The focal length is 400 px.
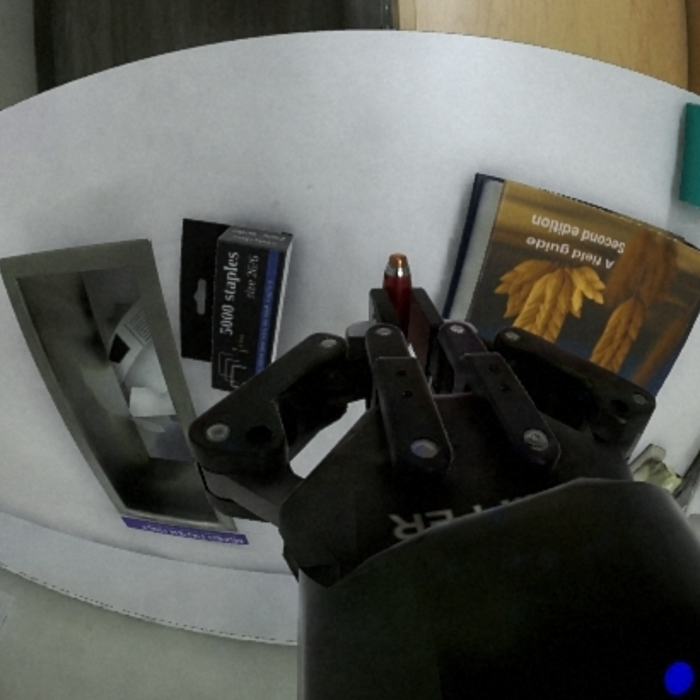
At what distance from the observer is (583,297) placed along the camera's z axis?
20.9 centimetres

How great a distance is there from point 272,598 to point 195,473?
0.200 metres

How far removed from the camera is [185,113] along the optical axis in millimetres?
189

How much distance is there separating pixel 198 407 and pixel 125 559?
382 millimetres

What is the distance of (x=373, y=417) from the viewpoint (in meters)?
0.095

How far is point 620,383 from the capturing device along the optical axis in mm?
100

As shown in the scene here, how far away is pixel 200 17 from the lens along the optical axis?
0.739 metres

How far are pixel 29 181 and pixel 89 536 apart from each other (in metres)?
0.534

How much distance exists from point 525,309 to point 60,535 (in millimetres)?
722

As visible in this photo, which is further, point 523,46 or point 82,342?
point 82,342

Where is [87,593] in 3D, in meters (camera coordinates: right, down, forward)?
(-0.373, 0.366, 0.415)

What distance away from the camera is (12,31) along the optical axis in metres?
0.528

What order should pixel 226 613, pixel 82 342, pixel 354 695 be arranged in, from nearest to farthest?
1. pixel 354 695
2. pixel 82 342
3. pixel 226 613

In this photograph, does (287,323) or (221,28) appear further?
(221,28)

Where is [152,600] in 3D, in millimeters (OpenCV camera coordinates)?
(-266, 355, 430)

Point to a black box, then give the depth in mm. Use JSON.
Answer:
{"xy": [245, 267], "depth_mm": 213}

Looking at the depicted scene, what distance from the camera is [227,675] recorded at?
1.215 ft

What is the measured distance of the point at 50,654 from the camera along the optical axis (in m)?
0.329
